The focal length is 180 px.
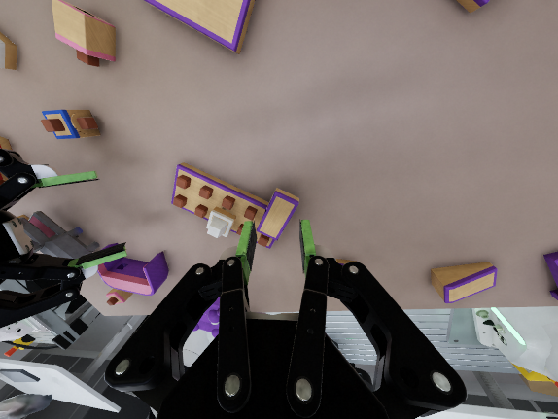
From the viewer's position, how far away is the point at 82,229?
1.094 ft

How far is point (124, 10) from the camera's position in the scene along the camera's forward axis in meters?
0.168

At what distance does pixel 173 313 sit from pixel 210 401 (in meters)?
0.041

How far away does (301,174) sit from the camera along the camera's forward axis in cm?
22.5

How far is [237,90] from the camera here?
190 millimetres

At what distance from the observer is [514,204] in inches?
8.32

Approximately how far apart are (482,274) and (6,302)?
19.44 inches

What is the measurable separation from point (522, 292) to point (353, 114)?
33.8cm

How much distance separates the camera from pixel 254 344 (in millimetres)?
80

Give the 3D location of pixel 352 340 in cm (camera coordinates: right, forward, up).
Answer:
(23.4, 61.2, -42.5)

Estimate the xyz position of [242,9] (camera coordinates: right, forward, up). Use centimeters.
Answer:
(-3.2, 14.7, 16.9)

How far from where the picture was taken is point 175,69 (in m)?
0.187

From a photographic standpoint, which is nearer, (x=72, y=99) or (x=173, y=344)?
(x=173, y=344)

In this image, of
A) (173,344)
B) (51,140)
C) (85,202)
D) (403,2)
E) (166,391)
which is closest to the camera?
(166,391)

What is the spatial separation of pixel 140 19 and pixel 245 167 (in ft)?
0.579

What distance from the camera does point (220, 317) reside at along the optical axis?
8.4 centimetres

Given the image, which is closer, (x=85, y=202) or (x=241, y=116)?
(x=241, y=116)

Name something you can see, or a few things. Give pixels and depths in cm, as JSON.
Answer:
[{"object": "angular wooden toy block", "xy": [98, 41], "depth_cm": 16.7}, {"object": "purple toy block", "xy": [136, 270], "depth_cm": 33.1}, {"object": "small rectangular toy block", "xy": [280, 205], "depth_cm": 21.4}]
